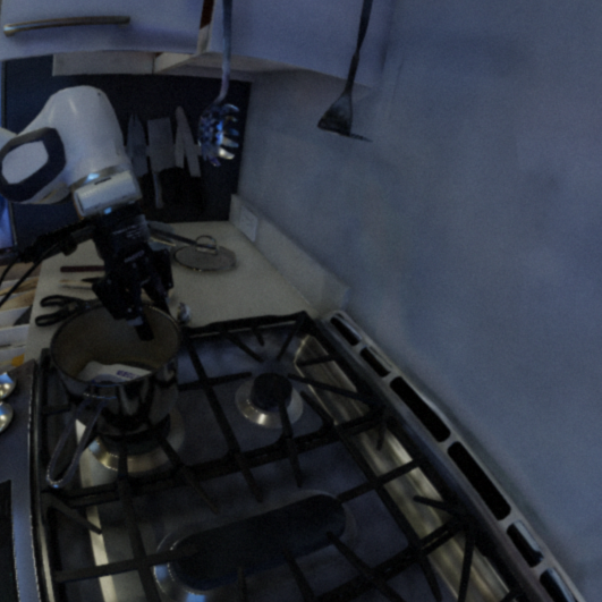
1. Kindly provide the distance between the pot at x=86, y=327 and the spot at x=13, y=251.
In the real scene, the pot at x=86, y=327 and the spot at x=13, y=251 are separated by 84.8 cm, point to point.
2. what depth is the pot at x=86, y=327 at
The estimated depth of the pot at x=86, y=327 from the camera is 44.1 cm.
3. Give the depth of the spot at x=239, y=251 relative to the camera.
Looking through the camera, the spot at x=239, y=251 is about 105.6 cm away.
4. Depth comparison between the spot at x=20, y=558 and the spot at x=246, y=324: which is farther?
Comparing how far the spot at x=20, y=558 and the spot at x=246, y=324 are from the camera, the farther is the spot at x=246, y=324.
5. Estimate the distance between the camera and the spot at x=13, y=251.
The spot at x=13, y=251 appears at a camera distance of 93.4 cm.
